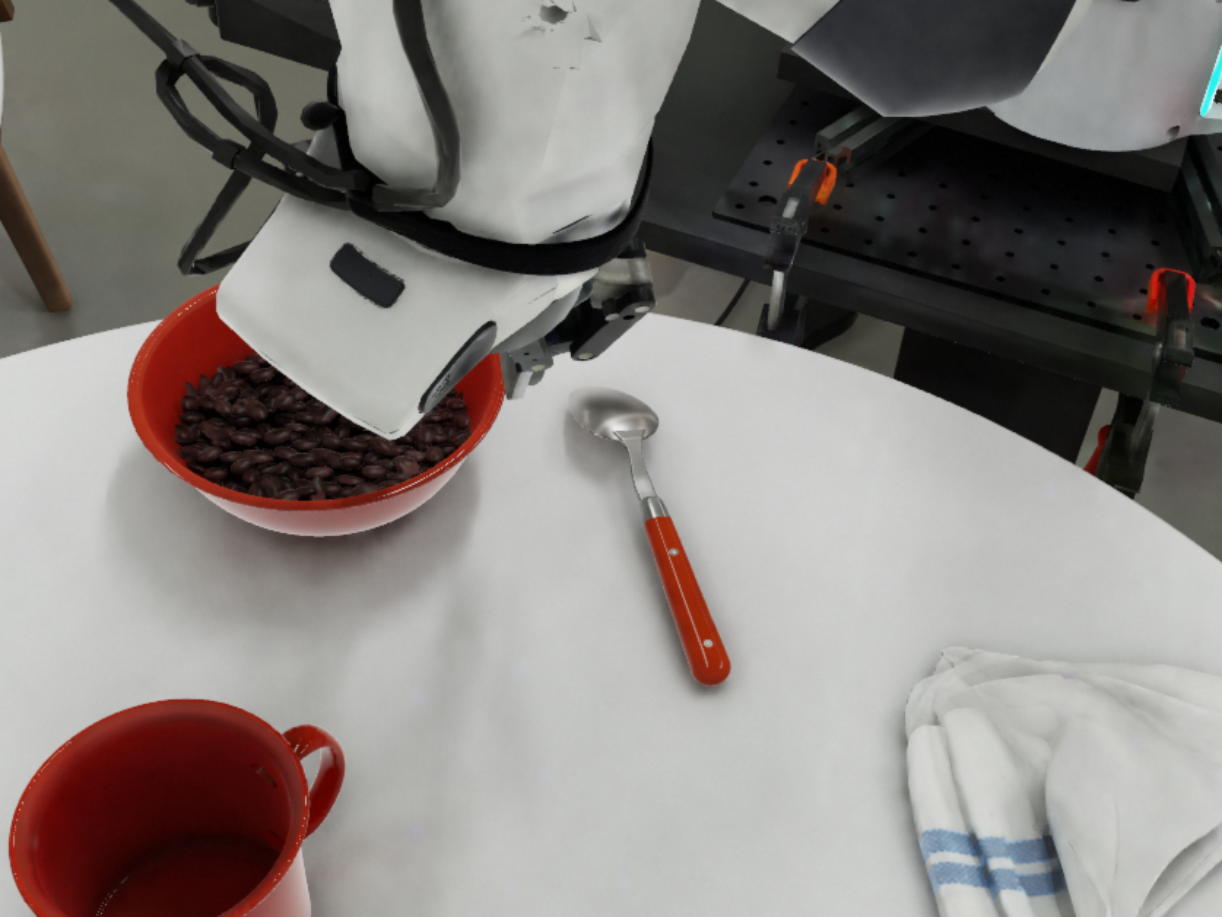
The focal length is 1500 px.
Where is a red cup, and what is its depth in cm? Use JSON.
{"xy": [218, 901], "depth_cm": 55.1}
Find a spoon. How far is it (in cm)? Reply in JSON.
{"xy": [632, 419], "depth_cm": 72.2}
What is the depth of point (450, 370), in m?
0.420
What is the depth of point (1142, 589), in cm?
71.2
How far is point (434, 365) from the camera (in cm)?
41.0
